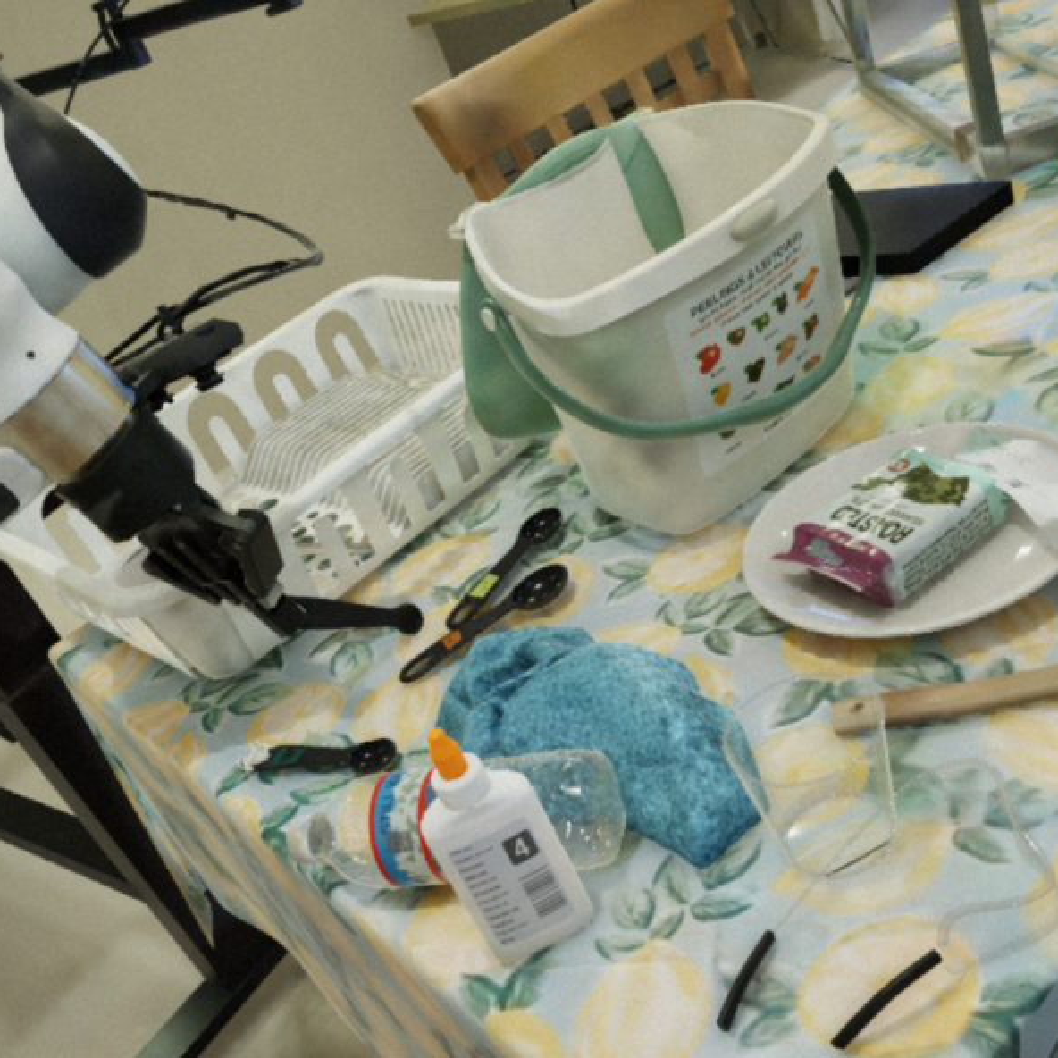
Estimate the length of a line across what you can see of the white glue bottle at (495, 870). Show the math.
Physical size: about 5.8 cm
Edge pixels: (455, 892), (557, 837)
Apparent size = sqrt((557 - 455)^2 + (892 - 837)^2) = 116 px
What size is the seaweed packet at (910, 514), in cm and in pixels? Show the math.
Physical size: about 11.3 cm
Edge pixels: (825, 582), (971, 466)
Apparent size = sqrt((971 - 825)^2 + (582 - 466)^2) = 186 px
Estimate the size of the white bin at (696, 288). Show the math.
Physical size: about 32.5 cm
Edge pixels: (646, 107), (693, 530)
Apparent size = sqrt((693 - 646)^2 + (530 - 107)^2) = 426 px
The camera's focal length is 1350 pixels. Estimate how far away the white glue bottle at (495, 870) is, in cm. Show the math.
Distance from the camera = focal length * physical size / apparent size = 1350 * 5.8 / 116 = 67.5 cm
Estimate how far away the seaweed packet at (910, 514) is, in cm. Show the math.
Distance from the camera = focal length * physical size / apparent size = 1350 * 11.3 / 186 = 82.0 cm
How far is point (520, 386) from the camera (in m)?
1.030
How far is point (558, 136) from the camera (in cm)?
152.9
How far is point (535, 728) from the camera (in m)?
0.766
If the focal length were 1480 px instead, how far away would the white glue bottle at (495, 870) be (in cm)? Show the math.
Distance from the camera = focal length * physical size / apparent size = 1480 * 5.8 / 116 = 74.0 cm
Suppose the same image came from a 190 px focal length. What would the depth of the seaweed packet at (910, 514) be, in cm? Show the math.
Distance from the camera = focal length * physical size / apparent size = 190 * 11.3 / 186 = 11.5 cm
